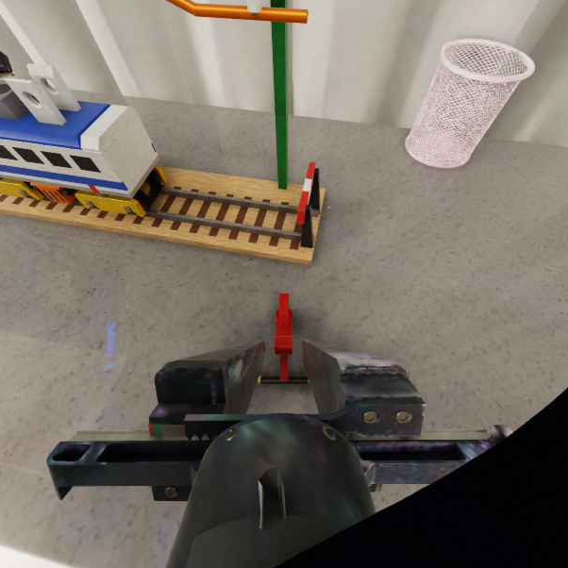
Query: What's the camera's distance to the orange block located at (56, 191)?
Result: It's about 25.7 cm away.
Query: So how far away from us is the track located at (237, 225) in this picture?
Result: Roughly 26.1 cm.
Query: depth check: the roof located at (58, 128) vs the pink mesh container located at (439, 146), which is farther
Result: The pink mesh container is further away.
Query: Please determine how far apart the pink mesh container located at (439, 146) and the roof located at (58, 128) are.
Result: Best guess: 42.3 cm.
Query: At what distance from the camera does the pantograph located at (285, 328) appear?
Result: The pantograph located at (285, 328) sits about 19.0 cm away.
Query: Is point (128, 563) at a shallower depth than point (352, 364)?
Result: no
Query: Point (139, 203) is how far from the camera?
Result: The camera is 25.5 cm from point (139, 203).
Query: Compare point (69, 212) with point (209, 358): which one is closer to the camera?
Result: I'd say point (209, 358).
